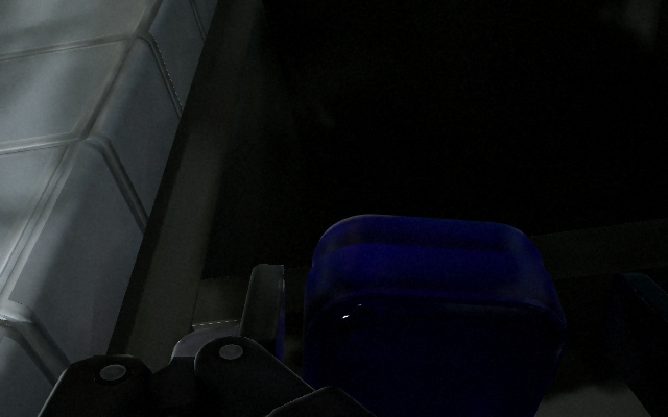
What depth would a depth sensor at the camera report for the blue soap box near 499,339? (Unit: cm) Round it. 16 cm.
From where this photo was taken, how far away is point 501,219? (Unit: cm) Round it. 49 cm.
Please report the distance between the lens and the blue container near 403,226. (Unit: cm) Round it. 17 cm.
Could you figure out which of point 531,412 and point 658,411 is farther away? Point 531,412.
